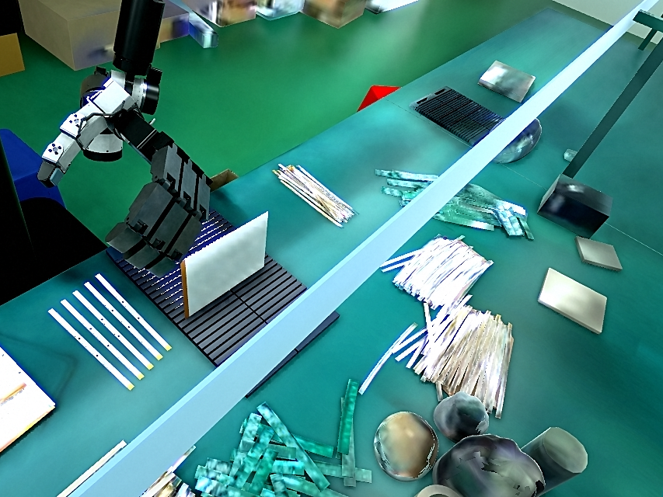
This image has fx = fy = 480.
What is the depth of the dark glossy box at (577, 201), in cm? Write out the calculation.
True span ≈ 14.4 cm
Opposite edges: (565, 228), (586, 185)
Apparent span = √((586 − 565)² + (228 − 185)²) = 48 px
Distance from the camera = focal length × true span ÷ apparent span = 480 × 14.4 ÷ 48 = 144.0 cm
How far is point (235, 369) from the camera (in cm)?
33.4
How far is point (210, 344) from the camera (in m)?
0.957
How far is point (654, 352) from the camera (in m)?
1.181
